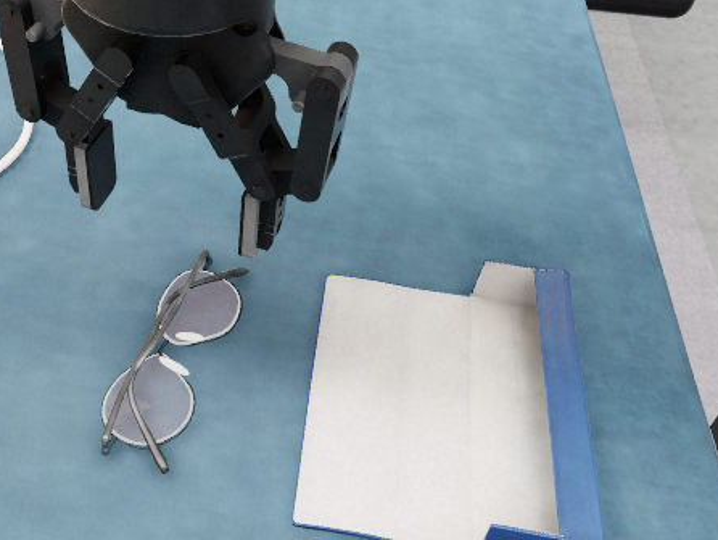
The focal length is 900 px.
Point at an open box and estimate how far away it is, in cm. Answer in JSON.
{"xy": [416, 463], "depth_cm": 44.9}
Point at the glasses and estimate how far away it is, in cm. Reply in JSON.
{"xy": [152, 381], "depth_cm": 47.8}
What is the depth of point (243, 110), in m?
0.354
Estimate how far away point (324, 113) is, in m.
0.316
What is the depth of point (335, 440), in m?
0.455
